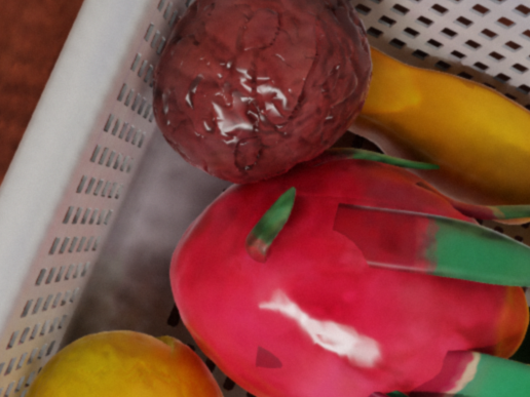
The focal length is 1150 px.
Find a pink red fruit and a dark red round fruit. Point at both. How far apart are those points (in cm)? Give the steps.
Pink red fruit: at (417, 340), depth ≈ 37.8 cm
Dark red round fruit: at (248, 54), depth ≈ 36.5 cm
Offset across the image ≈ 10.7 cm
Depth offset = 37.8 − 36.5 = 1.3 cm
Straight-line distance = √(offset across the image² + depth offset²) = √(10.7² + 1.3²) = 10.8 cm
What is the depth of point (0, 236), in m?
0.331
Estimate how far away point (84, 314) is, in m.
0.438
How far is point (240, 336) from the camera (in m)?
0.382
